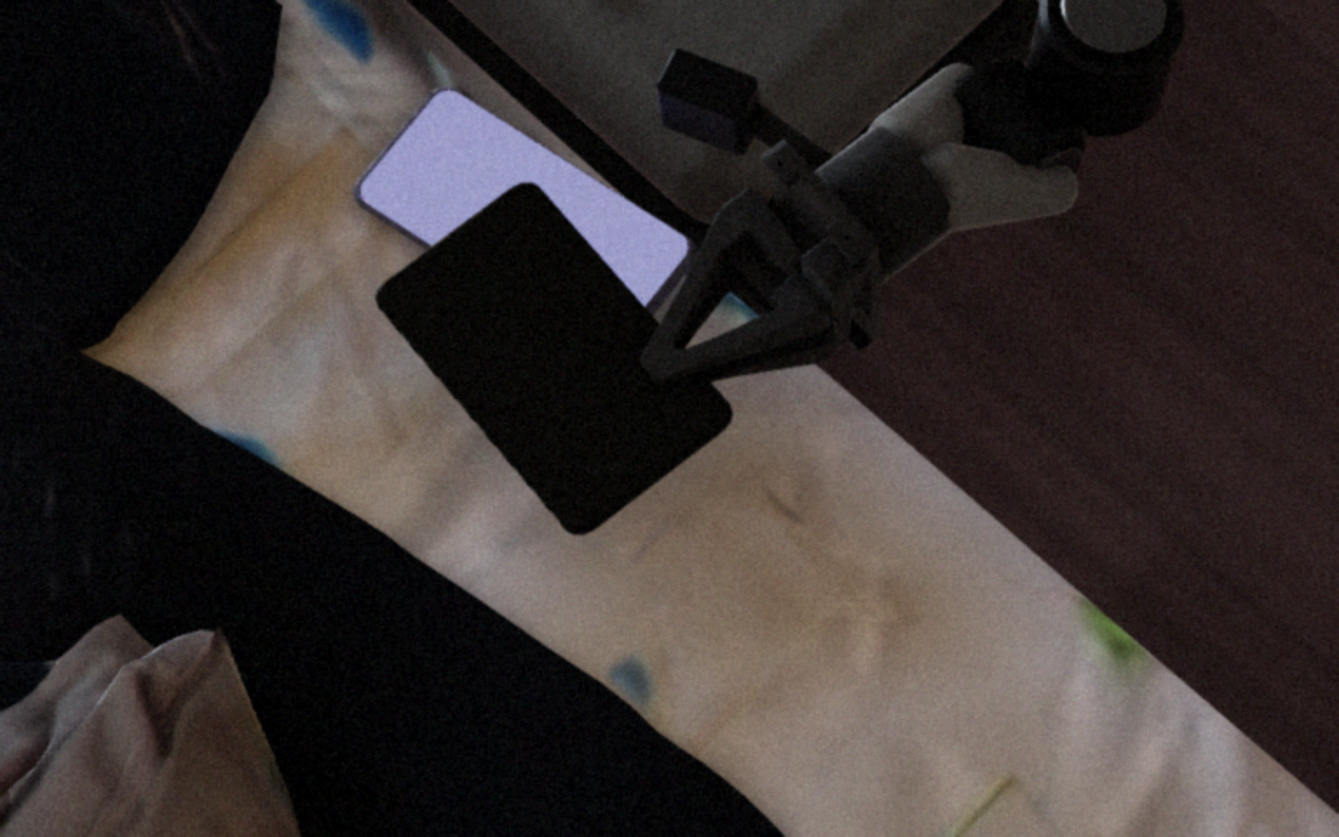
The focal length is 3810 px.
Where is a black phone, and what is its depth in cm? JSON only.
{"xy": [511, 293], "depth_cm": 165.3}
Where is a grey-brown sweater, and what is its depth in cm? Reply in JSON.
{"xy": [166, 790], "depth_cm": 157.3}
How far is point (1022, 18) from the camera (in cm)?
213.2
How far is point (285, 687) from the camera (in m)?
1.654
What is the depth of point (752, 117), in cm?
167.5
